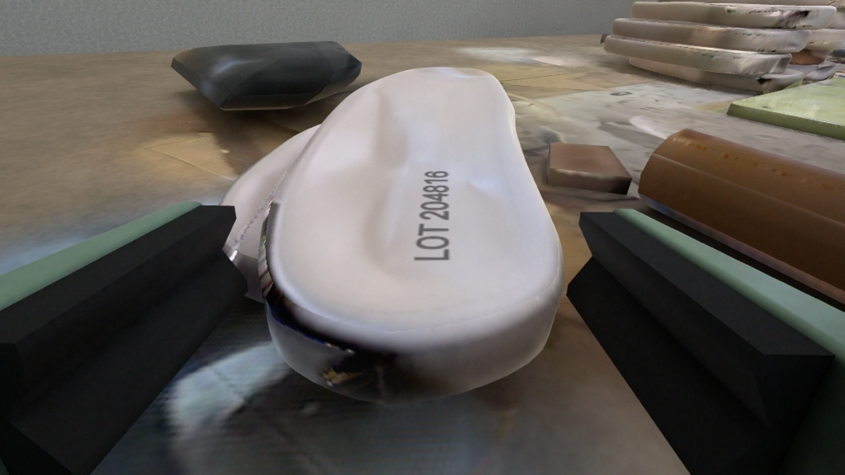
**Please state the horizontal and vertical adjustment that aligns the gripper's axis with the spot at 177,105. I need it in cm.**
left by 22.6 centimetres and up by 2.1 centimetres

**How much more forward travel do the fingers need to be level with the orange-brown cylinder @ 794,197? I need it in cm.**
4.0 centimetres

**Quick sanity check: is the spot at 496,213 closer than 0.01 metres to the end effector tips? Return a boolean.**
false

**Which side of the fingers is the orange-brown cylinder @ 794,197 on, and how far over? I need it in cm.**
right by 13.9 centimetres

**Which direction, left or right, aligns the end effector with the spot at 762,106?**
right

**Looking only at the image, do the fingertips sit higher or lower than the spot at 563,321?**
higher

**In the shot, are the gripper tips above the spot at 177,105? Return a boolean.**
false

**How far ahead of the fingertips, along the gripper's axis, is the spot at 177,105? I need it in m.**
0.285 metres

